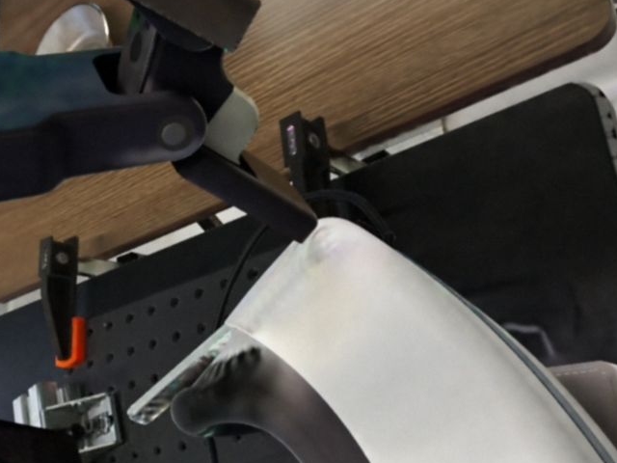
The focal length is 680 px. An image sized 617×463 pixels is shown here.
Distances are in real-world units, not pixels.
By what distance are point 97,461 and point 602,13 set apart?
0.450m

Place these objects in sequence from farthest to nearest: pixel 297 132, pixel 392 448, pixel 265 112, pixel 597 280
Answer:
pixel 265 112
pixel 297 132
pixel 597 280
pixel 392 448

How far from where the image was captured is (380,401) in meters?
0.200

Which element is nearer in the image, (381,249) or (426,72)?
(381,249)

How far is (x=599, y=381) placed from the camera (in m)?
0.260

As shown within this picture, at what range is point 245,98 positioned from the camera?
12.5 centimetres

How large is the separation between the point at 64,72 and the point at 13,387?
57.7 centimetres

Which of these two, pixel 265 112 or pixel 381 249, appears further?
pixel 265 112

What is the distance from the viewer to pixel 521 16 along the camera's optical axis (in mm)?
389

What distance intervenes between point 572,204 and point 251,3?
10.84 inches

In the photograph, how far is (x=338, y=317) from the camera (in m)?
0.218

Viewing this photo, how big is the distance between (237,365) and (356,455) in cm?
6.2

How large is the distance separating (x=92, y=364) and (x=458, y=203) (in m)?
0.325

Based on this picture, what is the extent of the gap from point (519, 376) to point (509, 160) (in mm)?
202

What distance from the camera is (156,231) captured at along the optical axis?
55.2 centimetres

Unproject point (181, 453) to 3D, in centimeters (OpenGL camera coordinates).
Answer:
(-8.6, -15.0, -45.4)

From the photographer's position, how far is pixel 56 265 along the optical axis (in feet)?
1.799

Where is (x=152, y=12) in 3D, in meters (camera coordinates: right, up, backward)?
(-0.024, 0.034, -0.104)

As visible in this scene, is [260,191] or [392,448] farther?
[392,448]

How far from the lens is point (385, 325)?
0.208 metres

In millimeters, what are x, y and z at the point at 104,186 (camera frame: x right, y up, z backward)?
(-183, 40, -606)

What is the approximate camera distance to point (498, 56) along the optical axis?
392 mm

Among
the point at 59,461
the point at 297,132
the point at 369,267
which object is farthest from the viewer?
the point at 297,132
